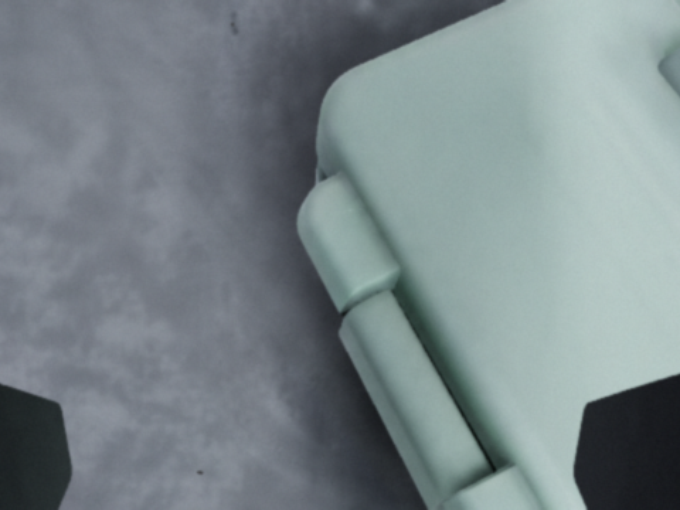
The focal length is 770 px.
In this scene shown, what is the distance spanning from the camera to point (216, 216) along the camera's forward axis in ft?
1.271

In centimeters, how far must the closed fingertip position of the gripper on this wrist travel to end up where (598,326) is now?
19.9

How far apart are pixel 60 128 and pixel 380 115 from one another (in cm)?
19.2

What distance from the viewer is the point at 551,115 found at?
1.008ft

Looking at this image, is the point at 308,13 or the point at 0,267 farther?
the point at 308,13

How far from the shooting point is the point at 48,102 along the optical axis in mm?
411

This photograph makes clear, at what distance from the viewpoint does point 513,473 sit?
10.44 inches

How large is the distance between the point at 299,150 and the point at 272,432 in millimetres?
146

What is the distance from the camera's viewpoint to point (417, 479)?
29.6 centimetres

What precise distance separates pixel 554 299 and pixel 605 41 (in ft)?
0.385

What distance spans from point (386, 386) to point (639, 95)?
0.154 metres

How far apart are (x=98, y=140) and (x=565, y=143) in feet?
0.780

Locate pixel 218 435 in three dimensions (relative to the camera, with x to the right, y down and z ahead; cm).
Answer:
(-5.5, 8.1, 34.6)

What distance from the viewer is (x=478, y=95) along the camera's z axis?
0.311m

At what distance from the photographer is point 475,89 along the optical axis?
1.024 ft

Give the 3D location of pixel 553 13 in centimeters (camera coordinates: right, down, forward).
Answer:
(9.0, -10.2, 32.7)

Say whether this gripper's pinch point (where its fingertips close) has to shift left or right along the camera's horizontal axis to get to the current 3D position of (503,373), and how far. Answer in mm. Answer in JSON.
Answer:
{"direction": "right", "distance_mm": 59}

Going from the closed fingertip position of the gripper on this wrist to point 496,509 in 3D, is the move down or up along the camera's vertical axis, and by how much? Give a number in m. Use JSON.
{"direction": "down", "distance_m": 0.063}

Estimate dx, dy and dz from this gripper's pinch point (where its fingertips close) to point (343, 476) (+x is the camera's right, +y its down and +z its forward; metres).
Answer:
(0.004, 0.075, 0.243)

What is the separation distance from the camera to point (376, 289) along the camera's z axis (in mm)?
300

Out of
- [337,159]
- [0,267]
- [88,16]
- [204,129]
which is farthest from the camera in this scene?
[88,16]

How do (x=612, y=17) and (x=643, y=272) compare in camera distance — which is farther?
(x=612, y=17)

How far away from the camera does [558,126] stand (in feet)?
1.002

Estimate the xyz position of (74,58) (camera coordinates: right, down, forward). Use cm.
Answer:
(-14.7, -10.8, 42.2)

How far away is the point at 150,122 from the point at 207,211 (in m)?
0.062

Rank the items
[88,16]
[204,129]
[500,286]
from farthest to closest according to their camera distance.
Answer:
[88,16]
[204,129]
[500,286]

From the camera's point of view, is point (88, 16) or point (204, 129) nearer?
point (204, 129)
